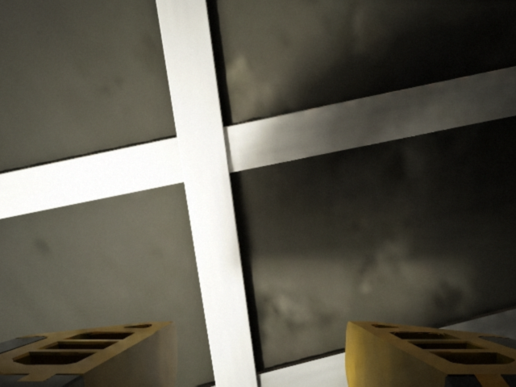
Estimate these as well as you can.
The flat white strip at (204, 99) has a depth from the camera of 150 mm.
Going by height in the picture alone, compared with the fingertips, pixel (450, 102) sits higher.
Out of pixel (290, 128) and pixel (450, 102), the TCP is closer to pixel (290, 128).
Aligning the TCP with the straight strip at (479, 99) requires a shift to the right.
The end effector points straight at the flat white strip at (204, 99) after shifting 17 mm left and 59 mm up.
